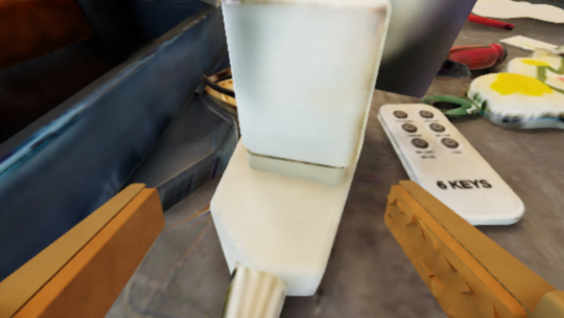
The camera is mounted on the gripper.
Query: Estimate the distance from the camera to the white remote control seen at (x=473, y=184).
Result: around 0.102 m
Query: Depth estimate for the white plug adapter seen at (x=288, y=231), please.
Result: around 0.068 m
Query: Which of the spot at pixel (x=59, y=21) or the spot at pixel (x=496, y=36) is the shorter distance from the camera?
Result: the spot at pixel (x=59, y=21)
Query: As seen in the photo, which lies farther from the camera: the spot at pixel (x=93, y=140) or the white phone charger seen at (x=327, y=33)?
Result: the spot at pixel (x=93, y=140)
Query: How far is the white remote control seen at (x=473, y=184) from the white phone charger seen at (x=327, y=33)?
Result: around 0.098 m
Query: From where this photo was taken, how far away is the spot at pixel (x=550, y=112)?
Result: around 0.134 m
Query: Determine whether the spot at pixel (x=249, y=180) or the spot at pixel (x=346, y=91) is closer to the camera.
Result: the spot at pixel (x=346, y=91)
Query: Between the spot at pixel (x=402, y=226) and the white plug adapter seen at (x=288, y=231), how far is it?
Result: around 0.030 m
